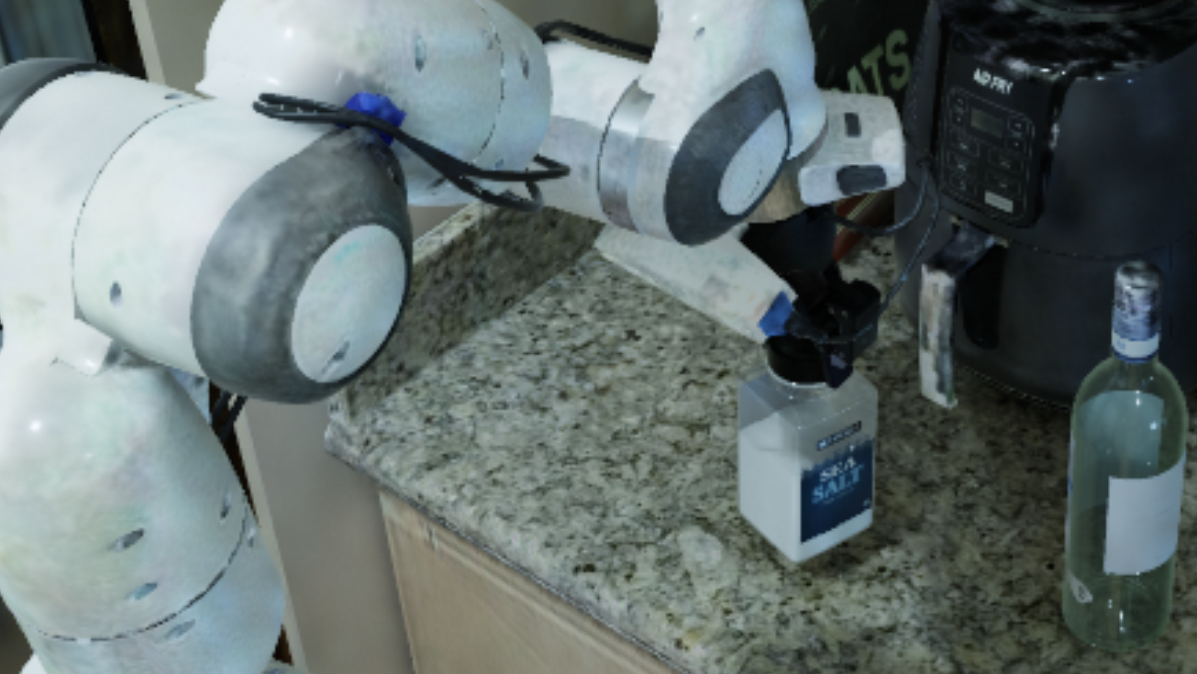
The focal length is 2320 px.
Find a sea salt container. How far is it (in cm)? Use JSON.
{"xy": [813, 474], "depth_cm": 158.3}
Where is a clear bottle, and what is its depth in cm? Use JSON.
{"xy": [1121, 425], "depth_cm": 147.4}
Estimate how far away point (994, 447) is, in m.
1.76
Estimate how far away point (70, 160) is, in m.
0.95
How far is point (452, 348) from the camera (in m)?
1.86
